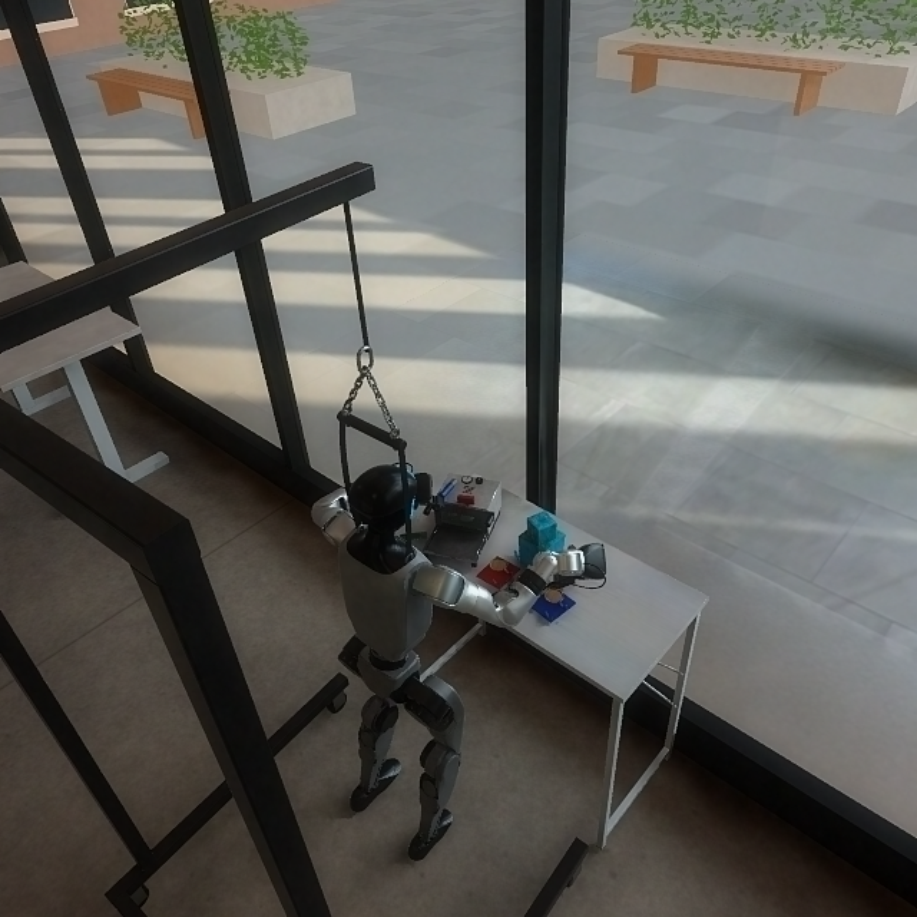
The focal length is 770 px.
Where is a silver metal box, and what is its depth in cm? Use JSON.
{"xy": [469, 532], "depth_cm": 216.8}
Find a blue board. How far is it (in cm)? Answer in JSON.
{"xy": [552, 608], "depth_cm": 195.7}
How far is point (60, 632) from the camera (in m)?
2.96
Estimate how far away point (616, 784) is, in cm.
235.7
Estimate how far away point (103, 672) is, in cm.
279.5
